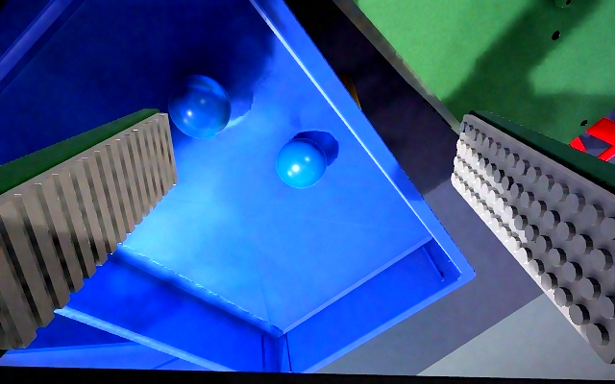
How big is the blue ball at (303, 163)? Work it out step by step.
True size ≈ 6.1 cm
Edges: (276, 163), (326, 163)
Size in the image = 326 − 276 = 50 px
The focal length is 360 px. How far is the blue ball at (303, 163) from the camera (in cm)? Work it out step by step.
Distance from the camera = focal length × true size ÷ size in the image = 360 × 6.1 ÷ 50 = 43.9 cm
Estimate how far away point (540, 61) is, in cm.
52.3
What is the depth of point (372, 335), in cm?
62.7
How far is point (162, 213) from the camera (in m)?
0.495
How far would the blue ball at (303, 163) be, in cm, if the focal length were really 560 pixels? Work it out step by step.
Distance from the camera = focal length × true size ÷ size in the image = 560 × 6.1 ÷ 50 = 68.3 cm
